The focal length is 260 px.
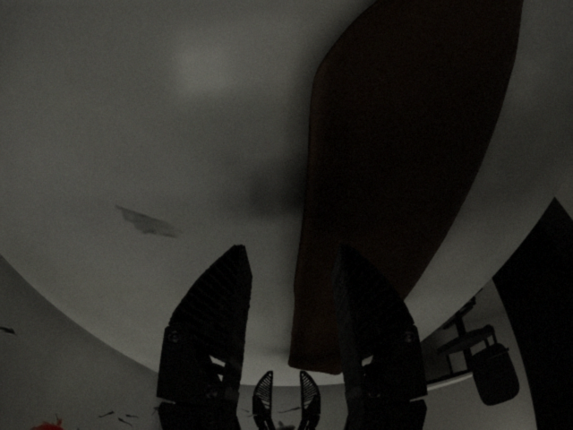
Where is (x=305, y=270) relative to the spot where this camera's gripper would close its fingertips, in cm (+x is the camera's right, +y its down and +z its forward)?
(1.1, 1.7, 4.9)

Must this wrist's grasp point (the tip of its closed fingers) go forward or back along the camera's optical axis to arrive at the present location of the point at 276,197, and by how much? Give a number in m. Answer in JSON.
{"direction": "forward", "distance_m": 0.019}

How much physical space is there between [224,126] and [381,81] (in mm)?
72

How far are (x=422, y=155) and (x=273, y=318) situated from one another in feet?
0.735

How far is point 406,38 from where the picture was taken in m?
0.072

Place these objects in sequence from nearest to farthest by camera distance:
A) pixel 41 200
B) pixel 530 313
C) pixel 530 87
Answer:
pixel 530 87
pixel 41 200
pixel 530 313

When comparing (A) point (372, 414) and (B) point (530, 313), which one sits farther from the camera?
(B) point (530, 313)

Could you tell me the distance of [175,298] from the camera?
0.783ft

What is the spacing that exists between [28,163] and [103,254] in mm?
106

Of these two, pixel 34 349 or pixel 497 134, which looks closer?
pixel 497 134

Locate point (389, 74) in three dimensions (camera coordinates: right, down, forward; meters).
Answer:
(0.039, -0.054, 0.083)

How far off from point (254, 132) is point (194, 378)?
0.105 meters

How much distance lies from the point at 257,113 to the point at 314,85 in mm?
30

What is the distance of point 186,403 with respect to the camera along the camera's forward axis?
0.220ft

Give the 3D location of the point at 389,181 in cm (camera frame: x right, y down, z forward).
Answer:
(5.2, -1.7, 12.0)

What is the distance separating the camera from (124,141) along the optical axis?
4.52 inches

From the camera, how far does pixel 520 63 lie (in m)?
0.076

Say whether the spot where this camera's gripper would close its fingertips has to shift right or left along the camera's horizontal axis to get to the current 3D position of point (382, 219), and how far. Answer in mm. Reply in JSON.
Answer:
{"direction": "right", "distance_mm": 52}

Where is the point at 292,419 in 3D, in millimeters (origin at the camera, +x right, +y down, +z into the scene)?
(20, 693, 675)

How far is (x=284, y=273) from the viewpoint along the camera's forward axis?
0.653 feet

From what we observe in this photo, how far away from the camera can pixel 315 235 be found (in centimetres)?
14.7

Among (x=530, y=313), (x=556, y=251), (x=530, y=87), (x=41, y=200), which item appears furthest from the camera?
(x=530, y=313)

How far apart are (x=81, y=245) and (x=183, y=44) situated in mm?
202

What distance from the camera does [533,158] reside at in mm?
115

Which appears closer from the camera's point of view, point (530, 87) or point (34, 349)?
point (530, 87)

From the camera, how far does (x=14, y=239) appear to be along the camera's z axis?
0.183m

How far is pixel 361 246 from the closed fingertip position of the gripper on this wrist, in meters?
0.053
